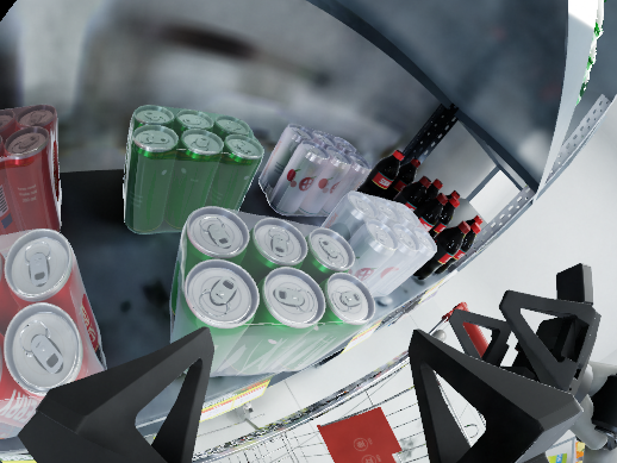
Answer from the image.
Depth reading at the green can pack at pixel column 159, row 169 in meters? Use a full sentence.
Measured from the camera, the green can pack at pixel column 159, row 169 is 0.26 m away.

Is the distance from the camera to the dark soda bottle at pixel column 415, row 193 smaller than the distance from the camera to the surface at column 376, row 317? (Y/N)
N

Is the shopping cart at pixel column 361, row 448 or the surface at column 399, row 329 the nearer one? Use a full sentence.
In the depth comparison of the shopping cart at pixel column 361, row 448 and the surface at column 399, row 329, the closer one is the shopping cart at pixel column 361, row 448.

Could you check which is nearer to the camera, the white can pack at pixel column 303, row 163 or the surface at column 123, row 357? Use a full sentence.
Of the white can pack at pixel column 303, row 163 and the surface at column 123, row 357, the shallower in depth is the surface at column 123, row 357.

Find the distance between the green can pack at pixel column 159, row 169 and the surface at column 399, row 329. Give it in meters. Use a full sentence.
A string stretched from the green can pack at pixel column 159, row 169 to the surface at column 399, row 329 would measure 1.87 m.

